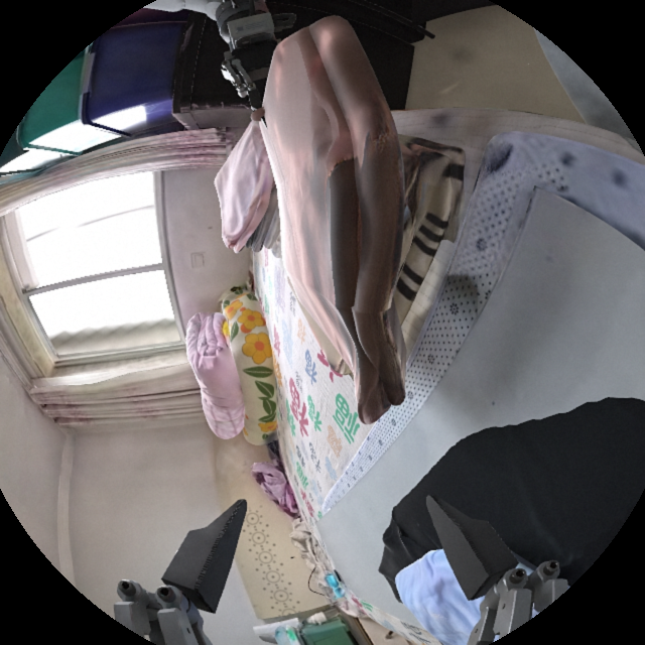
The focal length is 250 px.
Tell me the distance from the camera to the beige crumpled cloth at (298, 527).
113.1cm
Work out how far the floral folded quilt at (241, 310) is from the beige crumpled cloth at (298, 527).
129.8cm
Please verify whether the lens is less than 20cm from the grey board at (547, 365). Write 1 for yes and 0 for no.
1
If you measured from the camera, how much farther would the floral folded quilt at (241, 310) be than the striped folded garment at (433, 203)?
97.7cm
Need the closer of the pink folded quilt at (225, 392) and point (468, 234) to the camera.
Point (468, 234)
